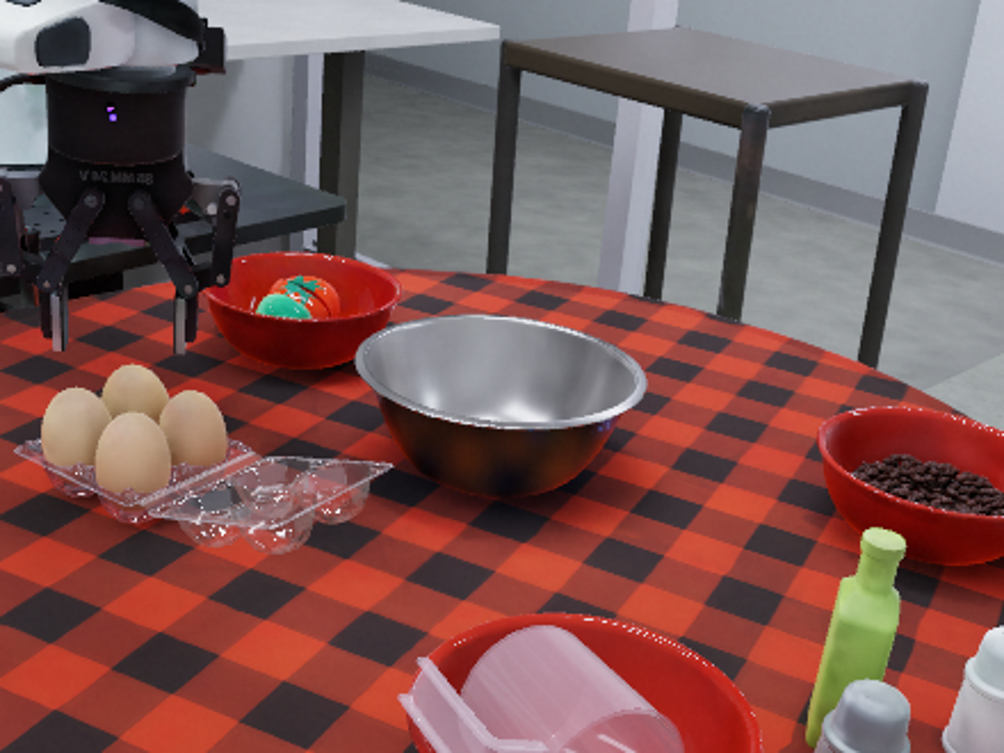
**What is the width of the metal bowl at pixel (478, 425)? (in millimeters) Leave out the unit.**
166

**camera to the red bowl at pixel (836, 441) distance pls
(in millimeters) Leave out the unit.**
964

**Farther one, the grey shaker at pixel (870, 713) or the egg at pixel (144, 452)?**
egg

